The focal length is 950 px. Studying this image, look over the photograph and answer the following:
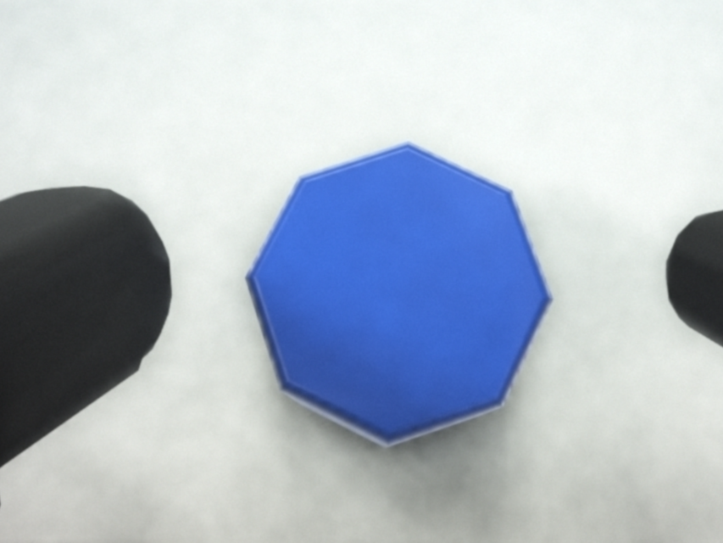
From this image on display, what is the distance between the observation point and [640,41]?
0.451 ft

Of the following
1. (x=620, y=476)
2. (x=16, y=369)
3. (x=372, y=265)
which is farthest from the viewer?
(x=620, y=476)

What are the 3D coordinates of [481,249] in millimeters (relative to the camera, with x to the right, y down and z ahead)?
(13, -2, 99)

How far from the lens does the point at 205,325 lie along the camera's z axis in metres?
0.130

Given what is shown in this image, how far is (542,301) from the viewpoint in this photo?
98 millimetres

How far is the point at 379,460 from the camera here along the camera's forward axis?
0.415 ft

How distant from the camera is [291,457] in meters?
0.127

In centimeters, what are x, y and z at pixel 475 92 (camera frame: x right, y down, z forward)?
(1.6, -2.6, 13.6)

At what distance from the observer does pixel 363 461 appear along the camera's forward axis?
127mm

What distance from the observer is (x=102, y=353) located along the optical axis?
0.087 metres

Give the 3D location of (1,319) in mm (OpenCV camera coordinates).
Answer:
(-28, 4, 74)

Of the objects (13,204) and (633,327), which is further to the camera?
(633,327)

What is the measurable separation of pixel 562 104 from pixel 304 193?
5.2 cm

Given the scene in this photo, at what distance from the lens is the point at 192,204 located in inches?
5.27

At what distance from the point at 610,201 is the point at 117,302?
0.074m

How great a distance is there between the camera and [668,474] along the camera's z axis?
126 millimetres

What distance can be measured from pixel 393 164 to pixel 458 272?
0.044ft

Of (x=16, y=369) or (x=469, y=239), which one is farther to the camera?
(x=469, y=239)

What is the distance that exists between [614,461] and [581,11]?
0.064 metres

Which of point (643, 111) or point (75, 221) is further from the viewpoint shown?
point (643, 111)

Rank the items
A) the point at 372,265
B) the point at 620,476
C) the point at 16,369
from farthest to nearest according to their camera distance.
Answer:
the point at 620,476
the point at 372,265
the point at 16,369

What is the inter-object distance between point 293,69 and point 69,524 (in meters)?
0.070
